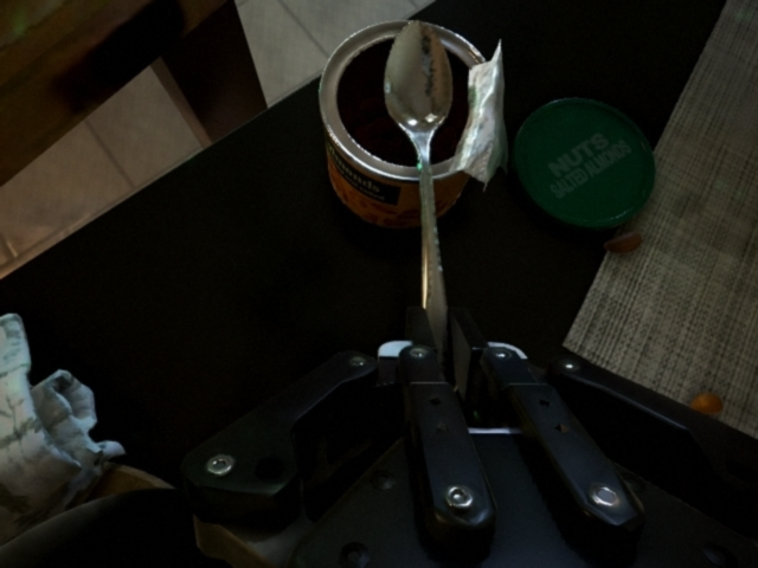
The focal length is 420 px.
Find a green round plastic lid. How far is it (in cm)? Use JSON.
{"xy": [556, 173], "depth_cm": 25.2}
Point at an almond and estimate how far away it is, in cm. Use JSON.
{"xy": [624, 246], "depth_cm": 24.3}
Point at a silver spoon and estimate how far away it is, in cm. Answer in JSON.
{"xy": [430, 96], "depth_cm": 20.7}
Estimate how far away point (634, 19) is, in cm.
29.0
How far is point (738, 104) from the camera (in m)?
0.28
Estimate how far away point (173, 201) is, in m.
0.24
